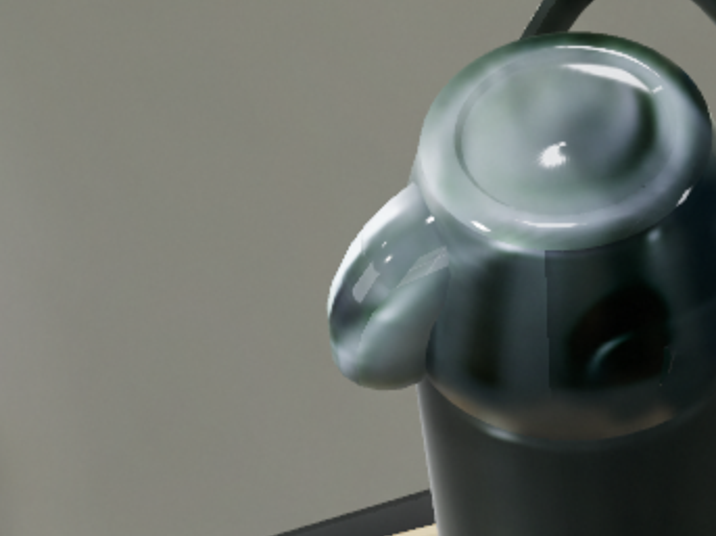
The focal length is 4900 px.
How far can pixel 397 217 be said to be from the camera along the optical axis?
139.2cm

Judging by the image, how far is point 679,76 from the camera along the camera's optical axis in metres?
1.396

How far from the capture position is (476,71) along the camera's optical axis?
55.31 inches

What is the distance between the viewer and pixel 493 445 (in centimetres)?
142.4

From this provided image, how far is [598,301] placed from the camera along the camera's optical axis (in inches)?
54.03

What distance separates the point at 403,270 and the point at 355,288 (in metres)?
0.018

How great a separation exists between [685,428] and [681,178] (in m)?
0.086

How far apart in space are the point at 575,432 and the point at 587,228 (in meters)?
0.072

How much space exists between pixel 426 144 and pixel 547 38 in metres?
0.051

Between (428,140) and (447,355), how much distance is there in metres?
0.063

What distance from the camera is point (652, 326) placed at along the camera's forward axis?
1.381 m

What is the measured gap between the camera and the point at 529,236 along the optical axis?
136.4 centimetres

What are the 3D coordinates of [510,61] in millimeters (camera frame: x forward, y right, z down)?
(1406, 44, -59)

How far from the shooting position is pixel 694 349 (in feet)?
4.570

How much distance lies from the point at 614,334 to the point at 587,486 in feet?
0.215

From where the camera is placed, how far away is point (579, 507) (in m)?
1.434

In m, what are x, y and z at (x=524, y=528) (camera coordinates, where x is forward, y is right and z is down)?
(1.449, 0.049, 0.077)

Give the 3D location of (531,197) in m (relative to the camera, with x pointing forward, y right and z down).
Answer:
(1.374, 0.049, -0.020)
